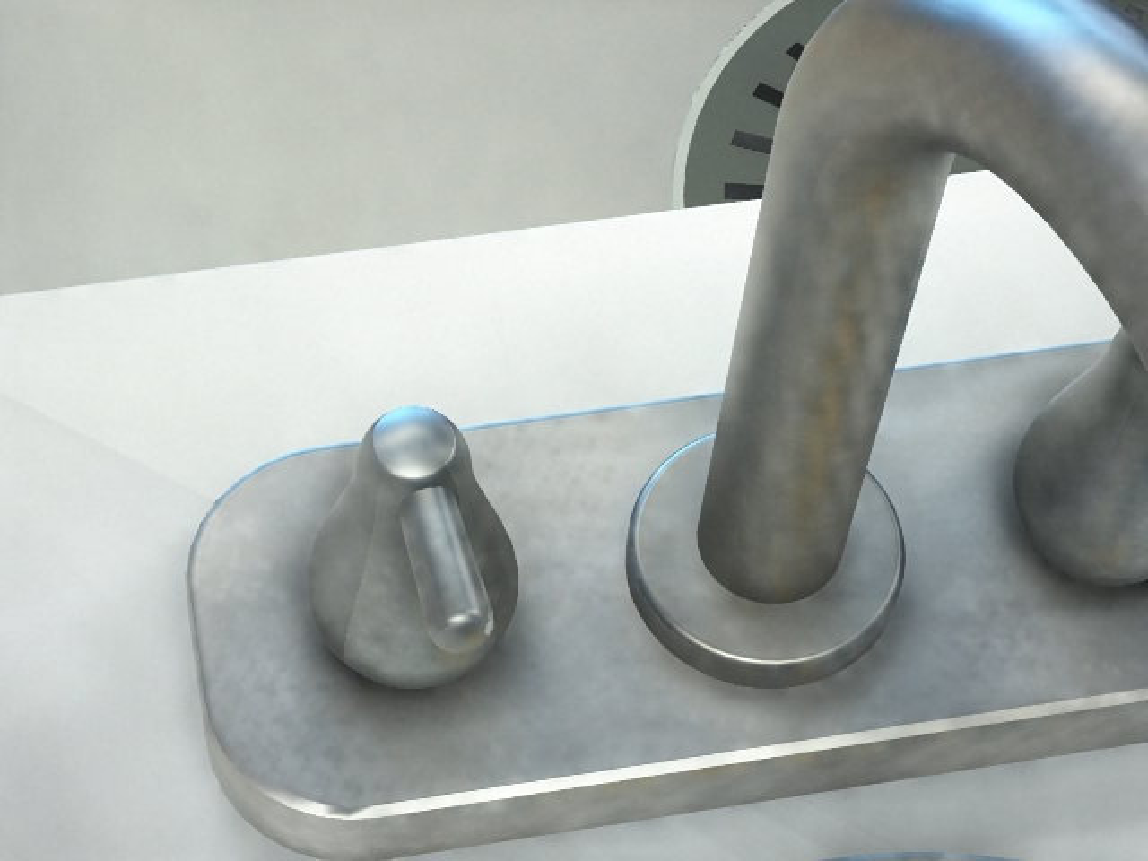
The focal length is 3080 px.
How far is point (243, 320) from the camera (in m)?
0.46
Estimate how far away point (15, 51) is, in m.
1.03
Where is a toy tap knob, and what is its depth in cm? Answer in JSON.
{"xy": [436, 558], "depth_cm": 37.1}
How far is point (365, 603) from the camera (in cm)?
39.3
